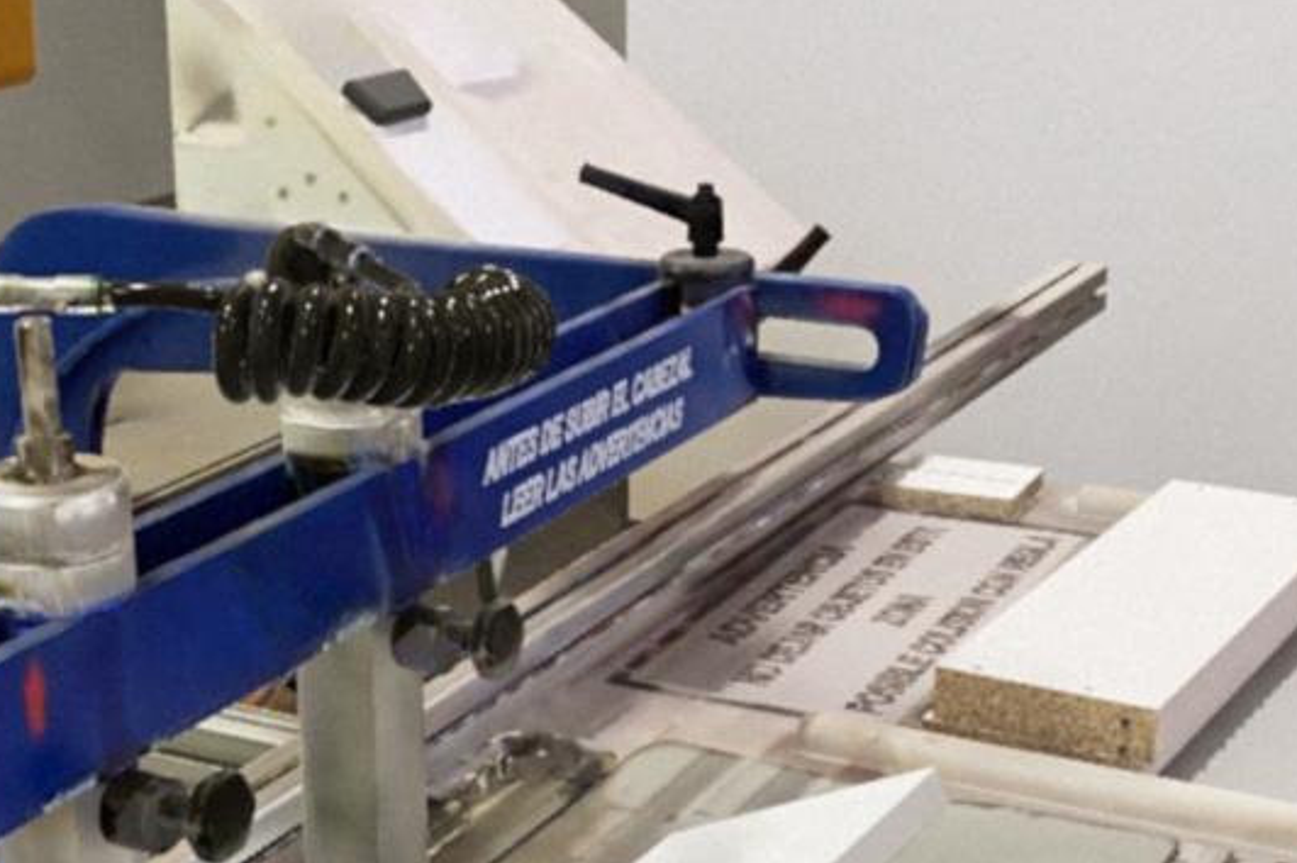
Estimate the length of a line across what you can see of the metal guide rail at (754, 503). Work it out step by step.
Real size ≈ 5.6 cm
Edge pixels: (730, 468), (777, 536)
Size in the image = √((777 − 730)² + (536 − 468)²) = 83 px
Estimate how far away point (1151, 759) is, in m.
1.41
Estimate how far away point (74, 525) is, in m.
0.88
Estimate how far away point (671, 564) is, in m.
1.60
